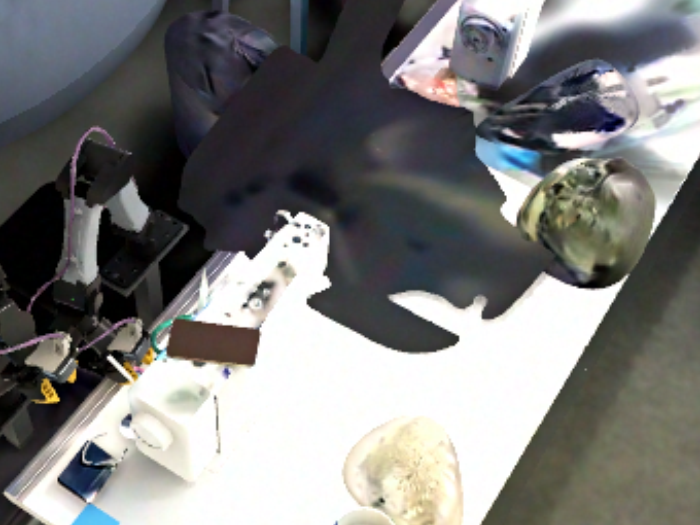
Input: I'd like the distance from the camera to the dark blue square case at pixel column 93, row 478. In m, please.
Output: 2.09
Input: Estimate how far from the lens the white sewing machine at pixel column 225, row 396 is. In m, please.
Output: 2.01
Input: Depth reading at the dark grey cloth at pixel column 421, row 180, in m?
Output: 2.48
